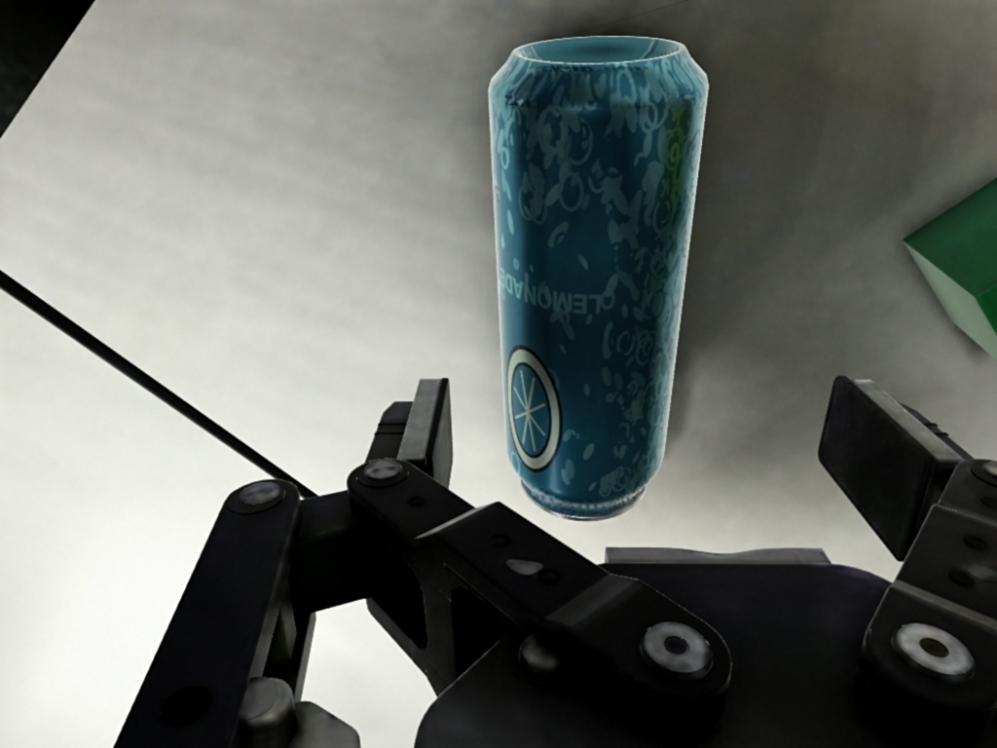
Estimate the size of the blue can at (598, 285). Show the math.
Physical span: about 17.1 cm
Edges: (598, 36), (598, 521)
Apparent span = 521 - 36 = 485 px
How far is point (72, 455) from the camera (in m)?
0.329
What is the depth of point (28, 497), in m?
0.345
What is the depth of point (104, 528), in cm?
35.7
